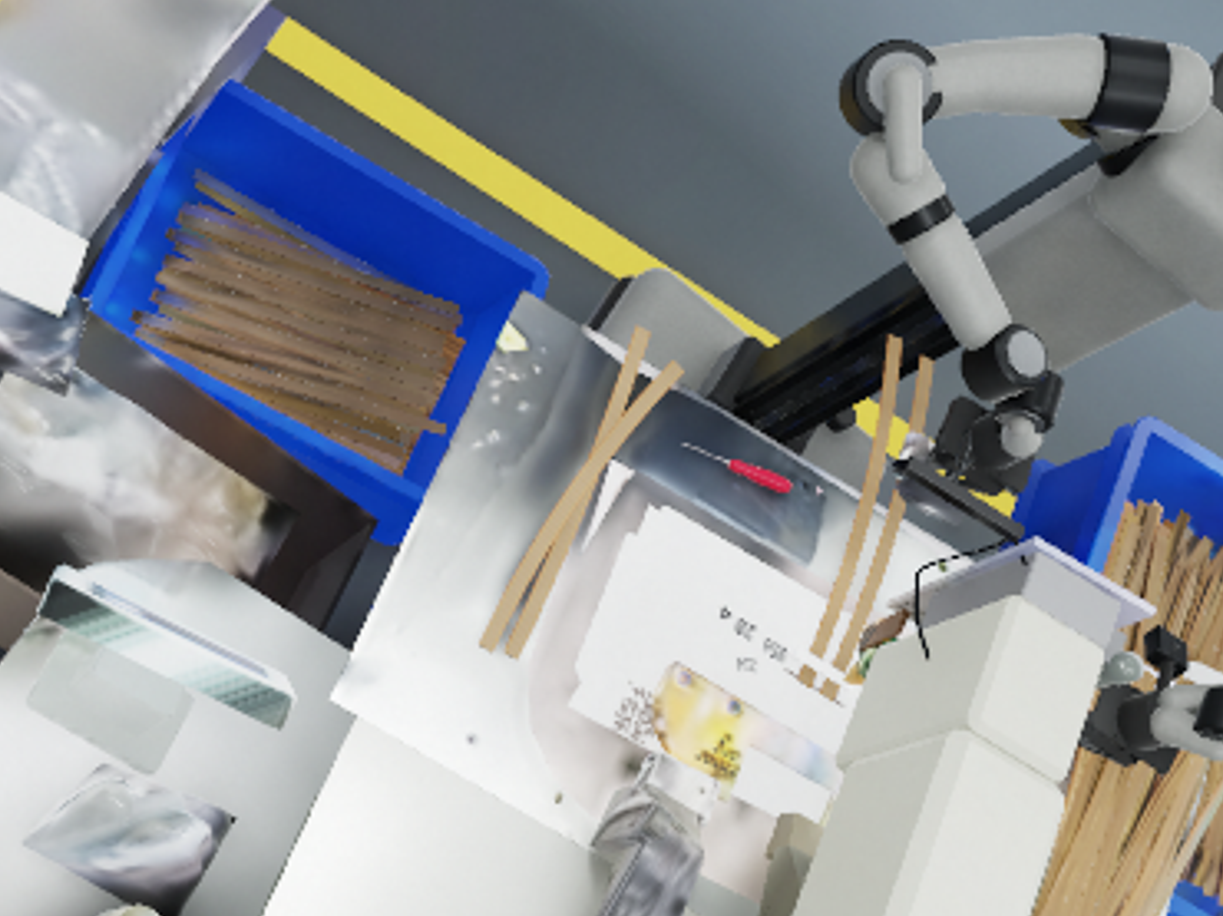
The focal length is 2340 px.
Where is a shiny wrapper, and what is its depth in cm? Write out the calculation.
Pixel: (147, 844)
Endpoints: (66, 795), (204, 873)
Size in the image = √((204 − 66)² + (873 − 795)²) = 159 px
Real size ≈ 15.5 cm
Distance from the camera = focal length × real size ÷ size in the image = 2340 × 15.5 ÷ 159 = 228.1 cm
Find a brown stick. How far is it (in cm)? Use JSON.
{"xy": [1092, 891], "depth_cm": 246.7}
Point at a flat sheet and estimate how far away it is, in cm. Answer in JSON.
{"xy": [709, 659], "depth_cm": 240.8}
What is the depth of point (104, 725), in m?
2.306
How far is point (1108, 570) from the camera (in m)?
3.008
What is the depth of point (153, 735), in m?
2.320
